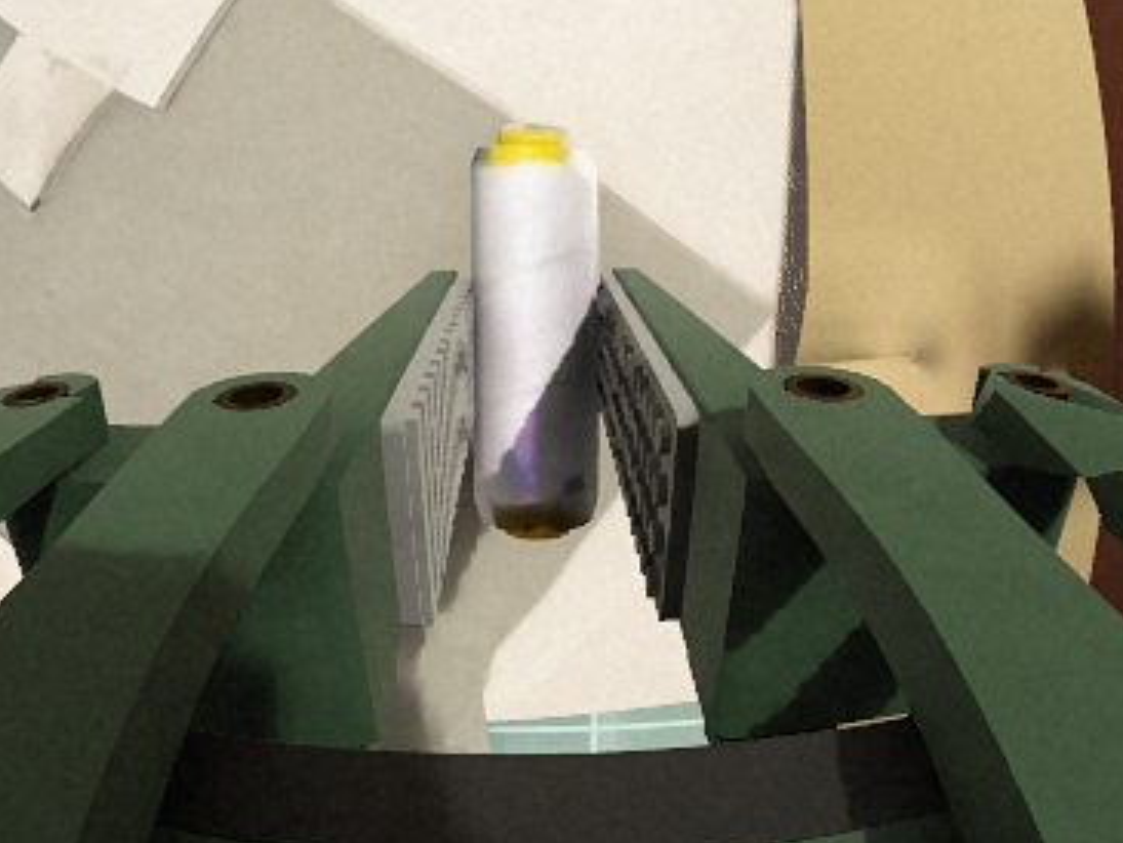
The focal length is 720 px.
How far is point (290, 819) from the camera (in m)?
0.02
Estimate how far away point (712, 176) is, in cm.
17.3
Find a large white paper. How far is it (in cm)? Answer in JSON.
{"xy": [681, 1], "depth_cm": 17.0}
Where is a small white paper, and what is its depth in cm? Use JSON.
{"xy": [29, 124], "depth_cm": 16.9}
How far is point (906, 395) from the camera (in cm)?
100.5
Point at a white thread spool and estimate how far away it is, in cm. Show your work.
Pixel: (509, 213)
Opposite edges: (535, 123), (535, 540)
Apparent size = 540 - 123 = 417 px
Real size ≈ 6.9 cm
Depth = focal length * real size / apparent size = 720 * 6.9 / 417 = 11.9 cm
